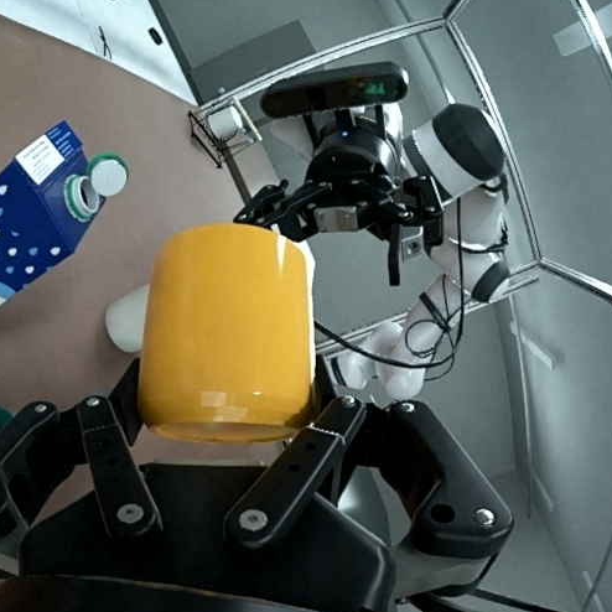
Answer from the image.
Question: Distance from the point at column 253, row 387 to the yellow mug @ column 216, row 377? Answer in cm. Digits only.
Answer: 1.2

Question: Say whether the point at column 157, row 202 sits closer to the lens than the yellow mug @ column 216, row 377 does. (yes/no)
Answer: no

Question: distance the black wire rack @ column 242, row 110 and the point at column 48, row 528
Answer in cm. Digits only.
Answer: 134.5

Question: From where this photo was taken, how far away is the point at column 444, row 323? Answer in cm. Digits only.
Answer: 84.1

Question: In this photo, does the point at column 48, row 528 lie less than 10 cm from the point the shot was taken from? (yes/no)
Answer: yes

